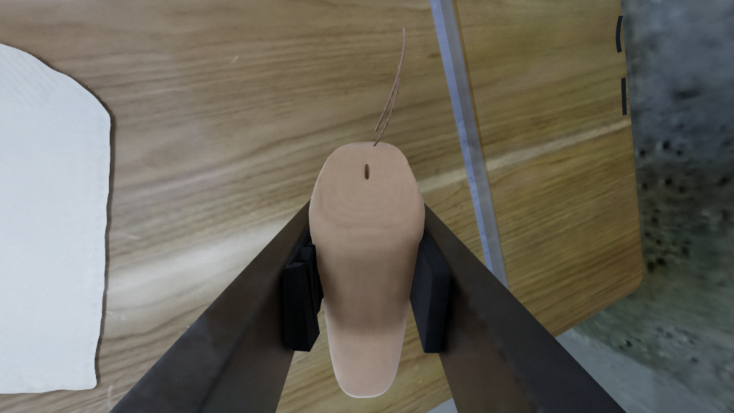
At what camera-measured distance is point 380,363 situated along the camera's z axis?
67 mm

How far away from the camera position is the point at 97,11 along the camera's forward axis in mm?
135

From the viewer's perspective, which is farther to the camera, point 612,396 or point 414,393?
point 612,396

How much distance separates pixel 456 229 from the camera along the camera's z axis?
0.21 meters

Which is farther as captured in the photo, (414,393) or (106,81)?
(414,393)

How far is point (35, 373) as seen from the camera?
5.50 inches

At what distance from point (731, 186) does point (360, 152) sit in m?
0.38

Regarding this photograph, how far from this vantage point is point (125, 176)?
0.476 feet

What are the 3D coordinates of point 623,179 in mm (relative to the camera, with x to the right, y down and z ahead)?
(313, -33, 273)

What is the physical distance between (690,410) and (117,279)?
64.9cm

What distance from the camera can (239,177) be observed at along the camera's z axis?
0.16 metres

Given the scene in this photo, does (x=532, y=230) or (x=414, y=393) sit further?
(x=532, y=230)

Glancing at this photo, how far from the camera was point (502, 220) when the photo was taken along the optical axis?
0.751 feet

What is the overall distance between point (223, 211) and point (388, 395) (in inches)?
8.62

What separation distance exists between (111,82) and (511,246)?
1.136 ft

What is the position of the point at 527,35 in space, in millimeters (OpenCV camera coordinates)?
(156, -167, 218)

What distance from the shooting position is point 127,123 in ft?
0.47

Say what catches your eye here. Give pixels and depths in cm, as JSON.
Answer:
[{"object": "beige rounded block", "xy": [373, 230], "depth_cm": 4.3}]
